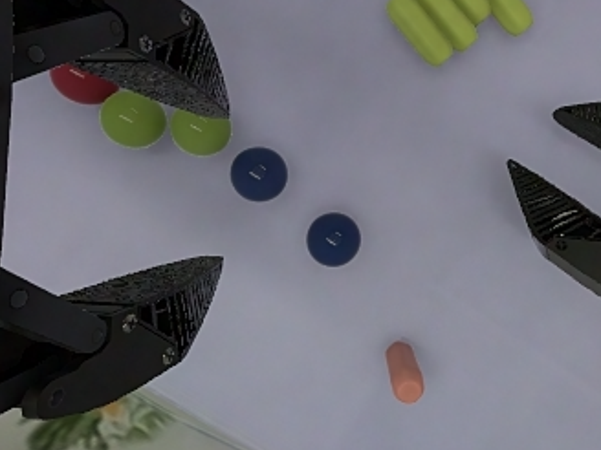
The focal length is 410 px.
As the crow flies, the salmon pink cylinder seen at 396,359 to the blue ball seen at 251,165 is 148 mm.
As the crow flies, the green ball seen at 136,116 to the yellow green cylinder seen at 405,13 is 170 mm.
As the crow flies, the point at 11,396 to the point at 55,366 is 10 mm.
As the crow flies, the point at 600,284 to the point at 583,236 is 24 mm.
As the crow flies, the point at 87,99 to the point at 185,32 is 146 mm.
